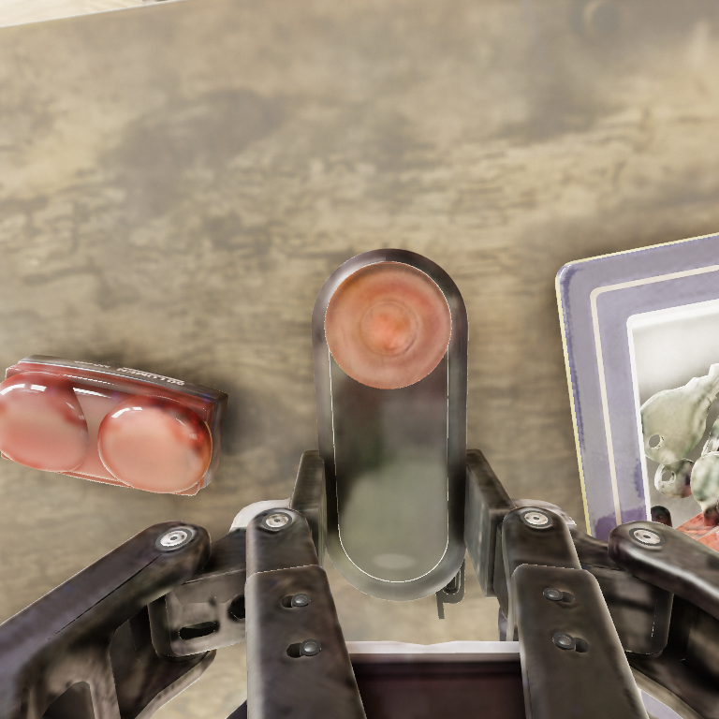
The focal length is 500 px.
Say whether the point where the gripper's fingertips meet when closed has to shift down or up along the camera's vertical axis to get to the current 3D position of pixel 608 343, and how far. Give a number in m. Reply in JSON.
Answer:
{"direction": "up", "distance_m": 0.040}

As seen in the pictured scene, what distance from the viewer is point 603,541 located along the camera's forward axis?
0.100 metres

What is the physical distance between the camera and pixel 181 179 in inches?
6.37

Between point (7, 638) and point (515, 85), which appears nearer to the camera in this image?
point (7, 638)

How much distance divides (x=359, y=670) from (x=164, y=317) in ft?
0.447

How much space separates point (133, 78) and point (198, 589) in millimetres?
152

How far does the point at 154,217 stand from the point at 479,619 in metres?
0.186

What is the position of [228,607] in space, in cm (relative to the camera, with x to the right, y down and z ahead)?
(-2.4, 4.6, 9.2)

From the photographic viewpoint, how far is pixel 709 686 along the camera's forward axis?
87mm

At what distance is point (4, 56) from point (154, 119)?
0.050 metres

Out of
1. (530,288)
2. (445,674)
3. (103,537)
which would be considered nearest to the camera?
(445,674)

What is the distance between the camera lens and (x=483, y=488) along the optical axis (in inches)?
4.60

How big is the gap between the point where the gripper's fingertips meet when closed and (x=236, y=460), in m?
0.063

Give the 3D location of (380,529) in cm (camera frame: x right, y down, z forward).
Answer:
(0.6, 4.5, 13.3)

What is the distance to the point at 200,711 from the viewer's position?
0.201m

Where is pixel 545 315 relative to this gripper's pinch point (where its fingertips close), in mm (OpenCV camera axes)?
(53, -50, 21)

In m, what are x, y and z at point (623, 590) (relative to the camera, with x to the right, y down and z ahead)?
(0.048, 0.042, 0.090)

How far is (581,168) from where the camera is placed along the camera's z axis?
15.8 centimetres

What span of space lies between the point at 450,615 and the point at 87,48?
230mm

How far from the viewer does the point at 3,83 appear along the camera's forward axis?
6.21 inches

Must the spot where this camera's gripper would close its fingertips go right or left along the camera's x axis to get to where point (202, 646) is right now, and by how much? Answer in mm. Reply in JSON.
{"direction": "left", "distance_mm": 38}

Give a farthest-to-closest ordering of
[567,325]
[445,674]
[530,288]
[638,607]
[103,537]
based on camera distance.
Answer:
[103,537]
[530,288]
[567,325]
[638,607]
[445,674]

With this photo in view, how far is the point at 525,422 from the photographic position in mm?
174

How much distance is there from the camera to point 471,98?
0.508 ft

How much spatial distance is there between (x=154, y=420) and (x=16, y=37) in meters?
0.129

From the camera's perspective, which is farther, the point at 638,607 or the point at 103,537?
the point at 103,537

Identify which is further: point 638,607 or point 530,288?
point 530,288
